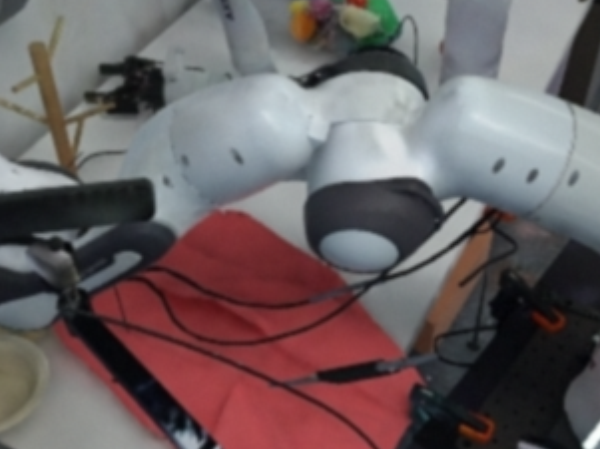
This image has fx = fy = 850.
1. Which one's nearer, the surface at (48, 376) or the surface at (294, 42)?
surface at (48, 376)
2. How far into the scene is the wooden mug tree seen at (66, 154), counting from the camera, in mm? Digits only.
1246
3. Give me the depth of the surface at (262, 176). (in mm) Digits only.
750
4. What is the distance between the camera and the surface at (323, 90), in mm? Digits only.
776
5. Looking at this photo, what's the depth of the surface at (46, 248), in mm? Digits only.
676
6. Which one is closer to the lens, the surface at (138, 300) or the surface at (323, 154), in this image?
surface at (323, 154)
